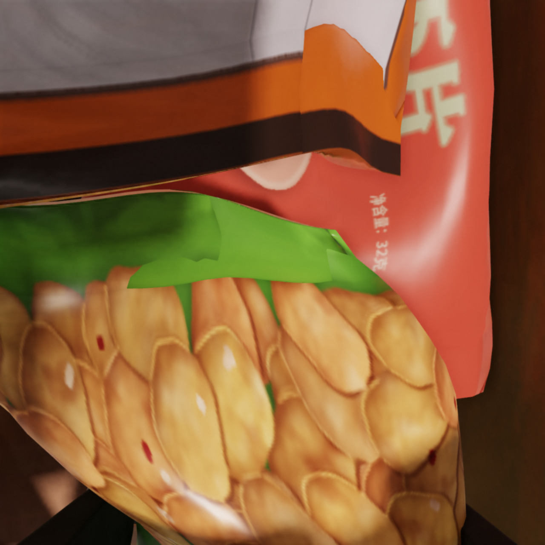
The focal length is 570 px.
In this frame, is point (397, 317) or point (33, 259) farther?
point (397, 317)

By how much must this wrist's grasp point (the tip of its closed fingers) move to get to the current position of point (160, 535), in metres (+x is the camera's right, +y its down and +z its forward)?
(-0.014, -0.011, -0.040)

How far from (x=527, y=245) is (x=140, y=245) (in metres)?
0.091

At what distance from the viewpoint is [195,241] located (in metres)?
0.071

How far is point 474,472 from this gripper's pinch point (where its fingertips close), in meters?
0.070

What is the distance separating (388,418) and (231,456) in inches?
0.97

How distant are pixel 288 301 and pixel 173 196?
0.074 feet

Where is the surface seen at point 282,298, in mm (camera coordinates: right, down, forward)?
(1, 4, 79)

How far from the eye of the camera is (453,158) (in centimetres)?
10.1

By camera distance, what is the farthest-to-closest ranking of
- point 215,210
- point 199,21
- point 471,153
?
point 471,153 → point 215,210 → point 199,21

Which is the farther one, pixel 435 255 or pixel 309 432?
pixel 435 255

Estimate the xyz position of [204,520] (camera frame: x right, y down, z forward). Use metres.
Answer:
(-0.008, 0.028, 0.064)

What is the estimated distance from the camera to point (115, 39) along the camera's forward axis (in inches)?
1.80

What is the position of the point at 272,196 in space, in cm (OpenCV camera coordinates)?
(0.0, -1.4, 10.9)

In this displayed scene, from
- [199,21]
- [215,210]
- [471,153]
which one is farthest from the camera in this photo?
[471,153]

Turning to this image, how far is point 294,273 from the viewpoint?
0.262 feet

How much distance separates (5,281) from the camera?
6.3 centimetres

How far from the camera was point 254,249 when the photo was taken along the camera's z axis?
0.076m

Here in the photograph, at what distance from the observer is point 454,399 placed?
0.092 m

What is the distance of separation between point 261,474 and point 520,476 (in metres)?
0.094

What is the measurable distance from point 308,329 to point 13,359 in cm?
3.7

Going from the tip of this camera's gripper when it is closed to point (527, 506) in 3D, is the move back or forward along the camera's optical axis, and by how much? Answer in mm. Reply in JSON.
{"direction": "forward", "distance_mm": 23}

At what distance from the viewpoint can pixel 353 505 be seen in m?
0.072

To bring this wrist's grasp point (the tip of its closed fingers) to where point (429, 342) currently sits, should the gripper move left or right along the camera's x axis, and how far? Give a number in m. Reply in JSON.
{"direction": "right", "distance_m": 0.025}

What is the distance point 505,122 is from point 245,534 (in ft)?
0.339

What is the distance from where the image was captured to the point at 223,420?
0.224 ft

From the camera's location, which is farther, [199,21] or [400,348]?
[400,348]
